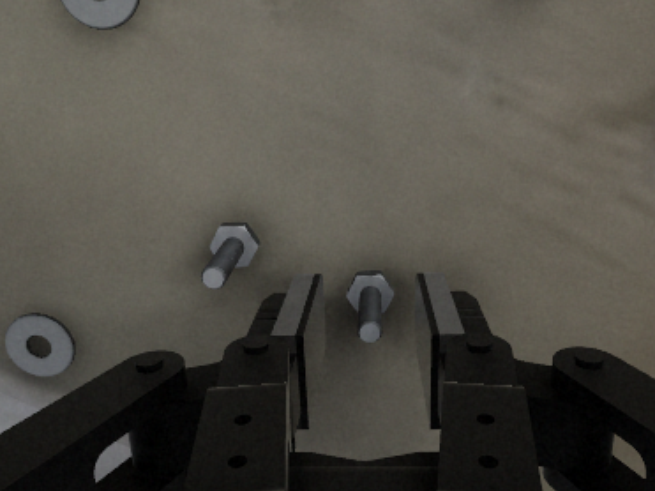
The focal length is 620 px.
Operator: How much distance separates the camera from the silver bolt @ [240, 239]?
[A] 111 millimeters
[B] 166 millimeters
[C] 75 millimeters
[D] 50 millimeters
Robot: [B] 166 millimeters
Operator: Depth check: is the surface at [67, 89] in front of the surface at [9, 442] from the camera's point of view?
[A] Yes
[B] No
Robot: [B] No
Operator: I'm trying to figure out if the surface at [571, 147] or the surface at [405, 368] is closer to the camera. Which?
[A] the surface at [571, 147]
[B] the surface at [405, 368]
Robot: [A] the surface at [571, 147]
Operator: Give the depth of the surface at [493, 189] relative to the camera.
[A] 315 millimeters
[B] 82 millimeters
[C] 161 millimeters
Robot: [C] 161 millimeters
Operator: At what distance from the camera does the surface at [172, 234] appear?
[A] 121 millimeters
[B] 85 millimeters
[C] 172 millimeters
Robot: [C] 172 millimeters
